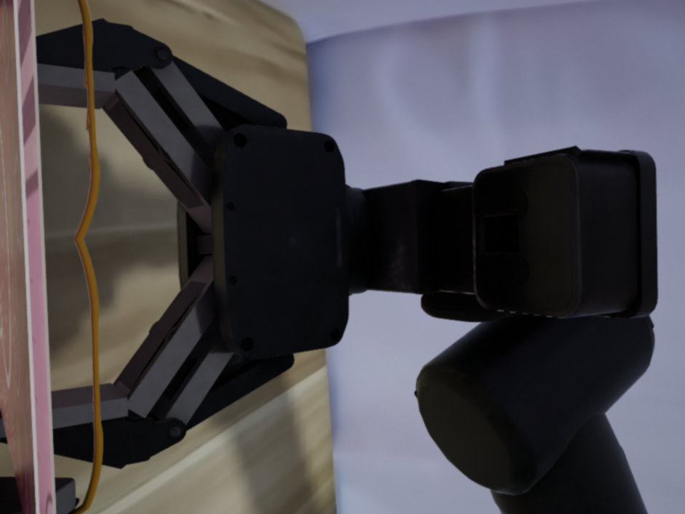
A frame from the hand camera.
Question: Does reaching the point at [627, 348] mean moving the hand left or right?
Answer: right

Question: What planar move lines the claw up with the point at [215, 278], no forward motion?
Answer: right by 0.020 metres; down by 0.013 metres

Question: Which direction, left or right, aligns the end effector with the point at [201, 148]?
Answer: right

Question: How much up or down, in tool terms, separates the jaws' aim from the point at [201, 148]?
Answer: up by 0.033 metres

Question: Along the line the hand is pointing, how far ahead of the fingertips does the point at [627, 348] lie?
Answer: about 0.170 metres

